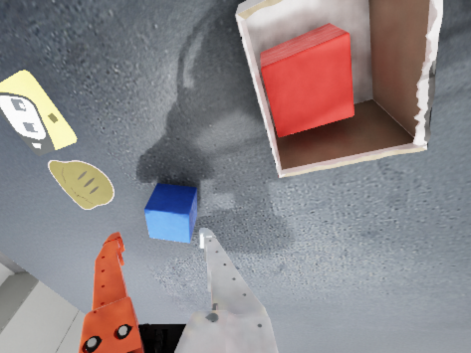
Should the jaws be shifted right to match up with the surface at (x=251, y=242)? Yes.
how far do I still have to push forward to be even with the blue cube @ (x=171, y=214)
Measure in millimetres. 5 millimeters more.
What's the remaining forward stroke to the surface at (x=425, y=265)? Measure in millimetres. Roughly 8 millimeters ahead of the tips.
